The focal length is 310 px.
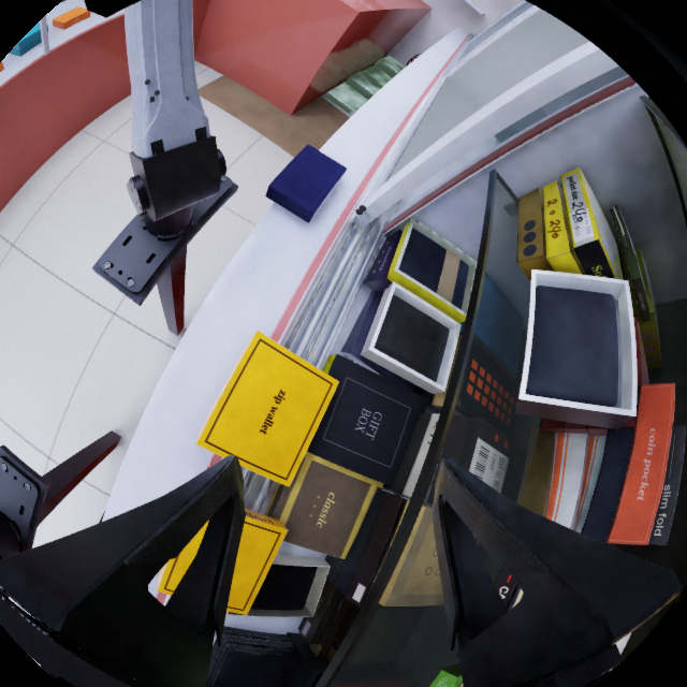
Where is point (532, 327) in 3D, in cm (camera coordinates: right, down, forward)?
(15.4, -1.3, 21.6)

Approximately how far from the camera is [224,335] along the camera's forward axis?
13.77 inches

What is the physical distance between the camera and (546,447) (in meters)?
0.237

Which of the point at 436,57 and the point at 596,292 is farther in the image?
the point at 436,57

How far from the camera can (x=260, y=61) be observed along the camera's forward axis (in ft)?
3.410

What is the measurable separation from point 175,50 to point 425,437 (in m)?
0.452

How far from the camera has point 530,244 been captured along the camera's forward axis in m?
0.256

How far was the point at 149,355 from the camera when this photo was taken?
920 mm

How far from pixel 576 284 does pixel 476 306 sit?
0.116 metres

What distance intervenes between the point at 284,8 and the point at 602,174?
149.6 cm

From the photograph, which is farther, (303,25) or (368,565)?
(303,25)

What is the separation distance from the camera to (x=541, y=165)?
25.0 centimetres

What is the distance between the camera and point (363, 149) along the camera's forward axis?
0.507 meters

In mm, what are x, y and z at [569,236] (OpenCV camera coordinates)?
(212, -100, 220)

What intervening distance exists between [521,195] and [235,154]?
4.313ft

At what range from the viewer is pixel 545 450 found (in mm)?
236
